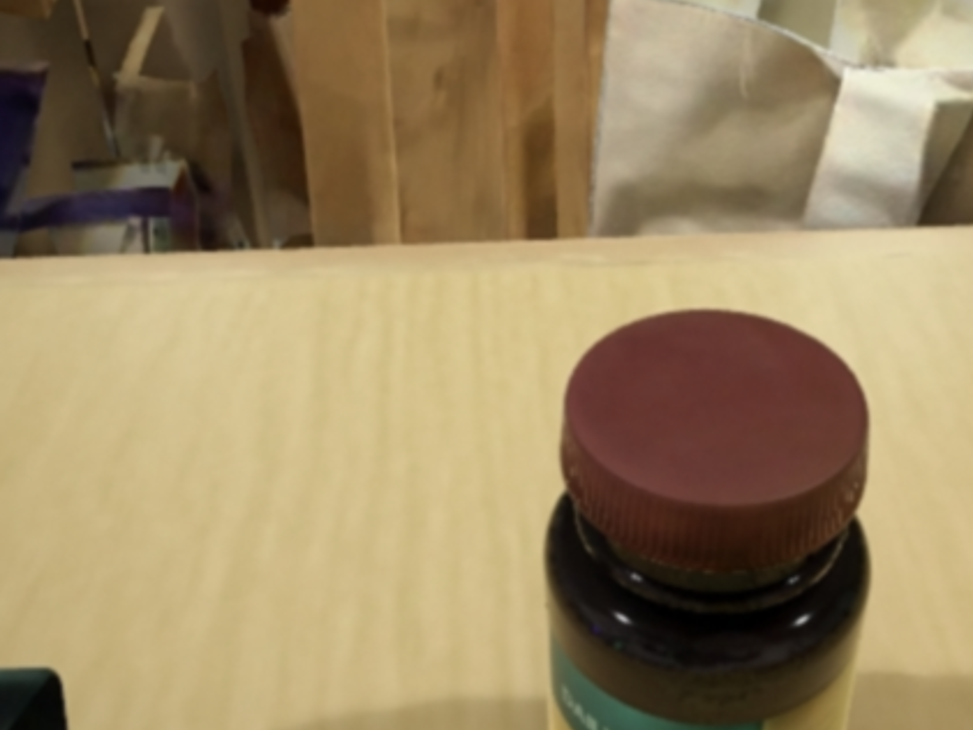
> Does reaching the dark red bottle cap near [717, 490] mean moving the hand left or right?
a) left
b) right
b
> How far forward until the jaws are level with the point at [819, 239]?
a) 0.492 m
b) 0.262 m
b
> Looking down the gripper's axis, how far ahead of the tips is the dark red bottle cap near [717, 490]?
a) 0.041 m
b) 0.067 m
a
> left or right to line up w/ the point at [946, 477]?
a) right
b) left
a
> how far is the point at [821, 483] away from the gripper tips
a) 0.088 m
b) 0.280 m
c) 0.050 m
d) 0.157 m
c
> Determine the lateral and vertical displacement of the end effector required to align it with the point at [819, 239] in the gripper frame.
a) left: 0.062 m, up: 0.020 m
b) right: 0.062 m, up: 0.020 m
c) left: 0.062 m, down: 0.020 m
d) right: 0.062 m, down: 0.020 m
d
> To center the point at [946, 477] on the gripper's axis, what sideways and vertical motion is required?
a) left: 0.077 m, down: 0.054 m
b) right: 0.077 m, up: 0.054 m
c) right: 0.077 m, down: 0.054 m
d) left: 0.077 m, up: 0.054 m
c
